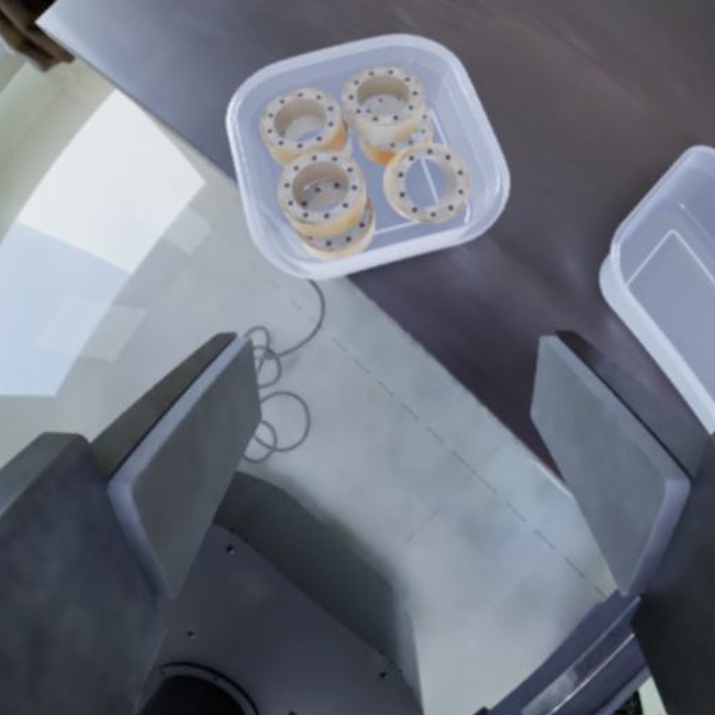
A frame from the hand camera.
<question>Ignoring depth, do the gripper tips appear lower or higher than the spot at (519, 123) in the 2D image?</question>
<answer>The gripper tips are lower in the 2D image.</answer>
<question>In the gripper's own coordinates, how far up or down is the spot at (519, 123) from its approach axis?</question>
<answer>It's 0.081 m up.</answer>
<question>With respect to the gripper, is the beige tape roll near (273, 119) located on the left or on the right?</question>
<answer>Hmm, left.</answer>
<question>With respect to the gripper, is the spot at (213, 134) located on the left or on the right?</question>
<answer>Hmm, left.</answer>
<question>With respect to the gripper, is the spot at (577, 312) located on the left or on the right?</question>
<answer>Hmm, right.</answer>
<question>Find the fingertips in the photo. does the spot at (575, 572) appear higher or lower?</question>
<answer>In the photo, the spot at (575, 572) appears lower than the fingertips.</answer>
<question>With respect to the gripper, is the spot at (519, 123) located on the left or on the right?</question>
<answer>Hmm, right.</answer>
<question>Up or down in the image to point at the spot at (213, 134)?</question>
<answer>The gripper should go up.</answer>
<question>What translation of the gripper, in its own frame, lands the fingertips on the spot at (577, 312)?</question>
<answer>It's 0.102 m right, 0.026 m down and 0.154 m forward.</answer>
